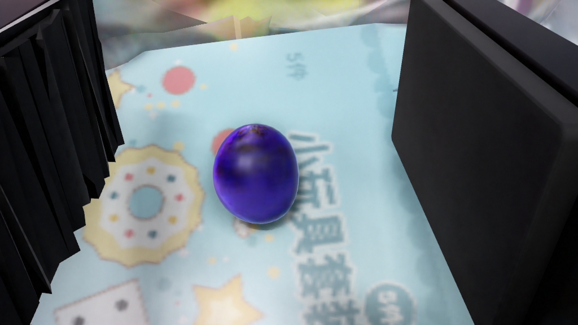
Question: I want to know how far the surface at [333, 263] is from the camera.
Answer: That's 3.9 in.

Question: Identify whichever of the surface at [420, 88] and the surface at [117, 71] lies farther from the camera.
Answer: The farther one is the surface at [117, 71].

Question: I'd like the distance from the camera to the surface at [276, 294].
Answer: Close to 3.8 in.

Question: What's the distance to the surface at [131, 230] from the camera position?
Answer: It's about 4.0 in away.

Question: The surface at [283, 18] farther than the surface at [168, 237] by?
Answer: Around 1.0 in, I think.

